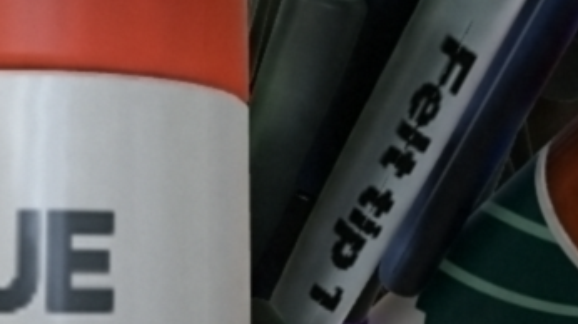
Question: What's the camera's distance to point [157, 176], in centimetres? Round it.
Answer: Approx. 7 cm

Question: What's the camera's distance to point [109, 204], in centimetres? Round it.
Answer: Approx. 7 cm

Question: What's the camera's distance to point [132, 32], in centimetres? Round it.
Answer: Approx. 7 cm

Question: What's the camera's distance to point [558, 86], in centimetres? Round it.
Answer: Approx. 21 cm

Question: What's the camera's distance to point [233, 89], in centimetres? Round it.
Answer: Approx. 8 cm

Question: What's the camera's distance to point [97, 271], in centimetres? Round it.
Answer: Approx. 7 cm

